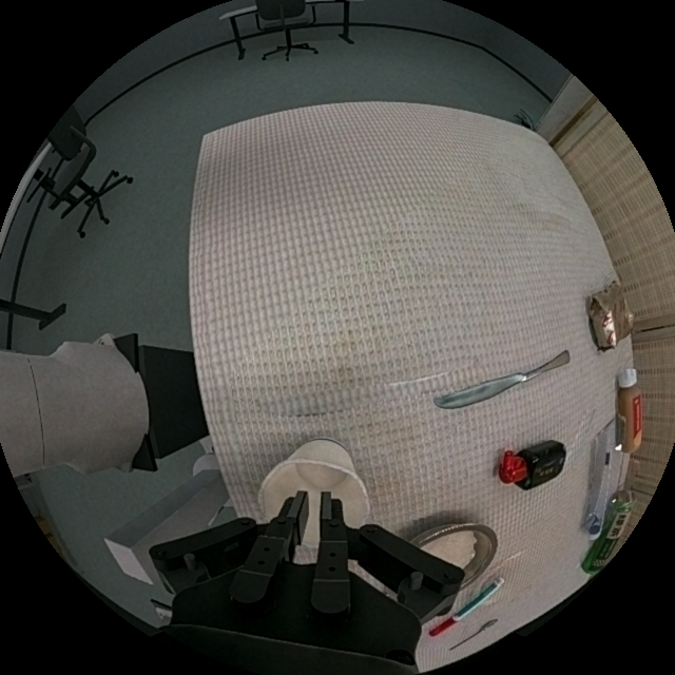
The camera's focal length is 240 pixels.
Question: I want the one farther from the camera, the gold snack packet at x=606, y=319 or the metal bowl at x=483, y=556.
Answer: the gold snack packet

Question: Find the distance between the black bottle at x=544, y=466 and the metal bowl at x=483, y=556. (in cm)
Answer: approx. 12.8 cm

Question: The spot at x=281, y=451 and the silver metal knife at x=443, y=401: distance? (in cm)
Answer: approx. 16.6 cm

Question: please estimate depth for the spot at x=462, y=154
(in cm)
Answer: approx. 26.2 cm

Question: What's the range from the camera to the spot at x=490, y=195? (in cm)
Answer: approx. 25.2 cm

